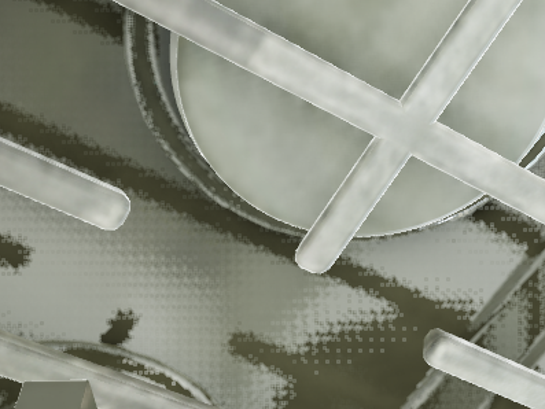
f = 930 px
Input: What's the camera's distance to the spot at pixel <275, 209>? Roughly is fine.
Output: 26 cm.
Input: What's the camera's distance to the spot at pixel <452, 240>? Roughly is fine.
Output: 30 cm.
Input: What's the camera's distance to the spot at pixel <162, 181>? Roughly is fine.
Output: 28 cm.
